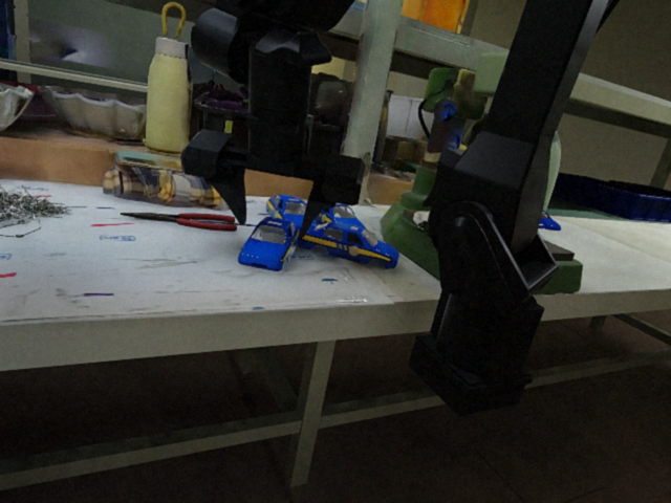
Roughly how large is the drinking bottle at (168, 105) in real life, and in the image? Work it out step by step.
Actual size ≈ 14.6 cm
Opposite edges: (166, 152), (171, 55)
Size in pixels = sqrt((171 - 166)^2 + (152 - 55)^2) = 97 px
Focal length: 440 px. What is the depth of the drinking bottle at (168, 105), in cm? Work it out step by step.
Depth = focal length * actual size / size in pixels = 440 * 14.6 / 97 = 66.2 cm
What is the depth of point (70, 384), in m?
1.274
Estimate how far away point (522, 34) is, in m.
0.257
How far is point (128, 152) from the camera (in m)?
0.648
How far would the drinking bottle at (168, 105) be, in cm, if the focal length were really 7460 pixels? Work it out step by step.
Depth = focal length * actual size / size in pixels = 7460 * 14.6 / 97 = 1122.8 cm
